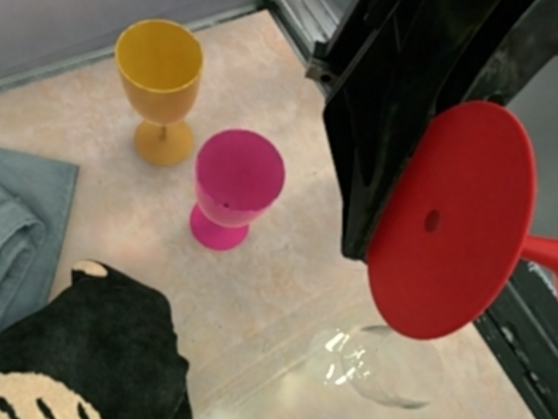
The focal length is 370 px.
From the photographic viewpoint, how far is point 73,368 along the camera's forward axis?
0.266m

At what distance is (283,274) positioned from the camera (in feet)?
1.587

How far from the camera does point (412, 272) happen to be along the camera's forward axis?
133mm

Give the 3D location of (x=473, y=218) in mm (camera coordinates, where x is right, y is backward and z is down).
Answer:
(54, -112, 3)

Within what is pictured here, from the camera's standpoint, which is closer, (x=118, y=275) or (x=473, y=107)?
(x=473, y=107)

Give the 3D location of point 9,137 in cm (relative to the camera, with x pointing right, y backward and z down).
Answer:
(-34.6, -43.9, -9.1)

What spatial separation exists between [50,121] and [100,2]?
0.193 metres

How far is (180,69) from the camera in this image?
1.351 feet

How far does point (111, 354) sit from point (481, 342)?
0.479 m

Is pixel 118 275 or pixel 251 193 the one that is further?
pixel 251 193

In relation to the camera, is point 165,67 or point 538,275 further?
point 538,275

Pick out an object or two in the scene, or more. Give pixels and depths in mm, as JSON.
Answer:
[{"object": "pink wine glass", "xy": [228, 191], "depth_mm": 424}, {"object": "yellow wine glass", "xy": [174, 67], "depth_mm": 412}, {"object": "clear wine glass", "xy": [377, 375], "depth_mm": 395}]

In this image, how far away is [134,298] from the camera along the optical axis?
33.2 cm

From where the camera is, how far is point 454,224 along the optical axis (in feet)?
0.393

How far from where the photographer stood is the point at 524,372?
53.5 centimetres

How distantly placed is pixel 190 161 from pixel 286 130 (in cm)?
15.2

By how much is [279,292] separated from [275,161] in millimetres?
191

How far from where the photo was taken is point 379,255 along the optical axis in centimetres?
15.7
